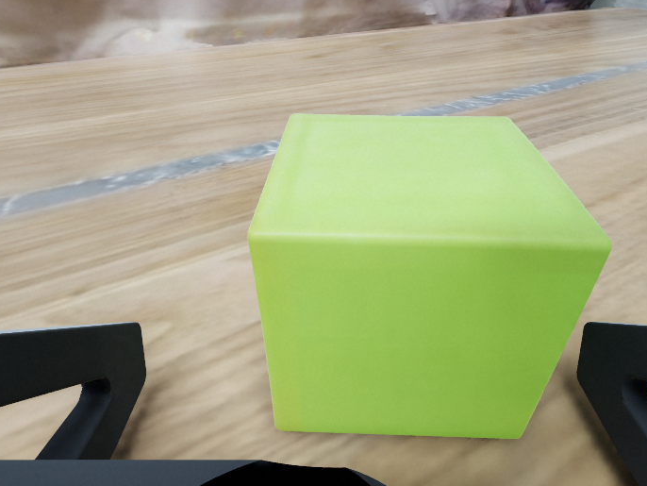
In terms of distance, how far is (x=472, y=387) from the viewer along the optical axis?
8.1 centimetres

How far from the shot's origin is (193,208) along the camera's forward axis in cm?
17.5

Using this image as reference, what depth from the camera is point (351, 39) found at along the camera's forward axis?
46.5cm

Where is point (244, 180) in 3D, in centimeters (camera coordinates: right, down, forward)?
(-3.6, -2.8, 19.4)

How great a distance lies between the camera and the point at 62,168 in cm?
20.7

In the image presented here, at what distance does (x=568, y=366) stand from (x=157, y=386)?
0.10 metres

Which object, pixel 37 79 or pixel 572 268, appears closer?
pixel 572 268

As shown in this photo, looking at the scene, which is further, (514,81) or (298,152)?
(514,81)

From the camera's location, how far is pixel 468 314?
0.228 feet

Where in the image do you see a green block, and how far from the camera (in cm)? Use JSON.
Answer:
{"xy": [381, 285], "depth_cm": 6.7}

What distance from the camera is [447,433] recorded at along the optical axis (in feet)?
0.30

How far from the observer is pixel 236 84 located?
323 millimetres

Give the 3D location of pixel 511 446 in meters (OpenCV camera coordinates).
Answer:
(0.041, 0.045, 0.090)

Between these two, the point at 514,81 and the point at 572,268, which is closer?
the point at 572,268

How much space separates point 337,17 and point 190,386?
0.47 metres

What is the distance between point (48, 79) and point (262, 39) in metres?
0.21

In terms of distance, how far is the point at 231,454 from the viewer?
0.09 m

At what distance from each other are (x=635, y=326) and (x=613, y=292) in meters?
0.06
